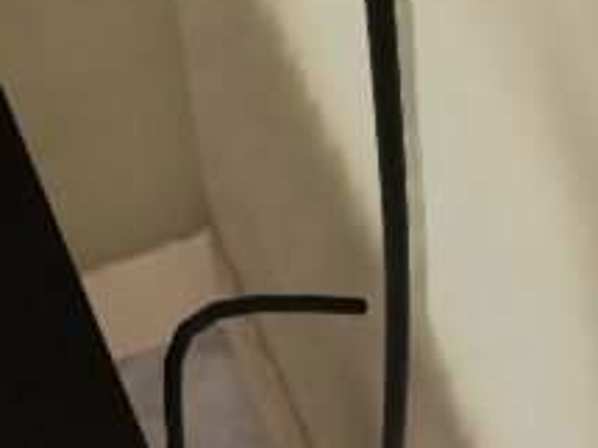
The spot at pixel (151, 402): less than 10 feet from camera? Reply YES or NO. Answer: YES.
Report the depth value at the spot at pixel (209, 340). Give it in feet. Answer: 5.8
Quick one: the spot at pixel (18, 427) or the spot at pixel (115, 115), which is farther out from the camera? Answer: spot at pixel (115, 115)
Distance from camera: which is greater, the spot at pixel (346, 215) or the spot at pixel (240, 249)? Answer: spot at pixel (240, 249)
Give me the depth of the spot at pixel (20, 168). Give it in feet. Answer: 3.1
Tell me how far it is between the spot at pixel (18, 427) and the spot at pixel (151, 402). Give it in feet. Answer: 2.8
